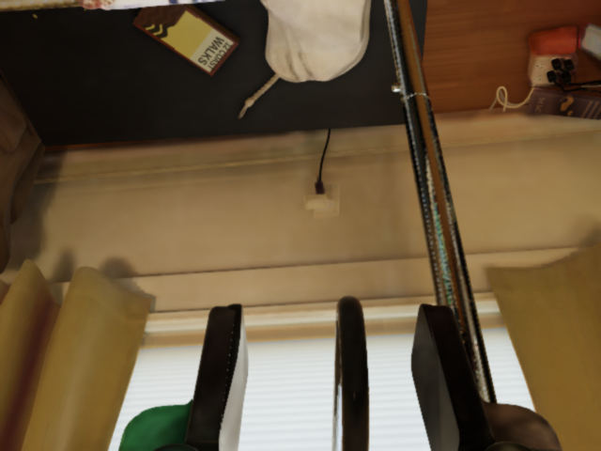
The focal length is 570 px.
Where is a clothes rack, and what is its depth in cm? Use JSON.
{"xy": [443, 265], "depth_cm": 38.4}
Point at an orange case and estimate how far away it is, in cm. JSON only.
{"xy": [557, 37], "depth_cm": 164.4}
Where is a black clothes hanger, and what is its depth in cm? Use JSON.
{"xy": [347, 366], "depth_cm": 13.7}
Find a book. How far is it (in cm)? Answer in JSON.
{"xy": [206, 54], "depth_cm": 118.3}
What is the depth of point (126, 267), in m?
1.656
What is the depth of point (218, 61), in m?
1.196
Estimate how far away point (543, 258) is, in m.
1.417
